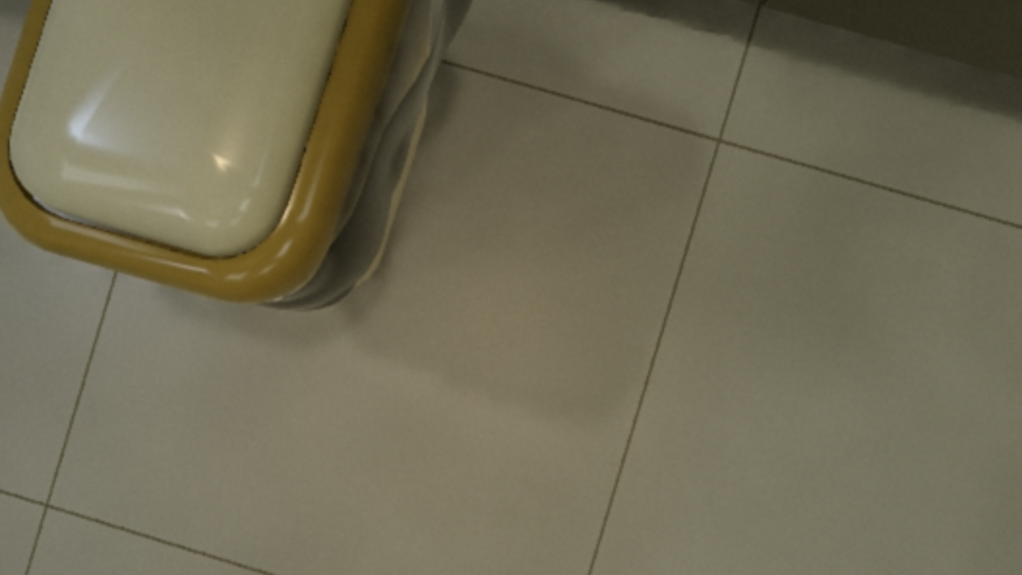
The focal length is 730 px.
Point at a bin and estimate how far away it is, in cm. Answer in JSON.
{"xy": [285, 126], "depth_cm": 37.5}
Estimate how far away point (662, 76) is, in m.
0.800
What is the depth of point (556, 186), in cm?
80.3
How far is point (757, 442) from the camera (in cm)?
79.5
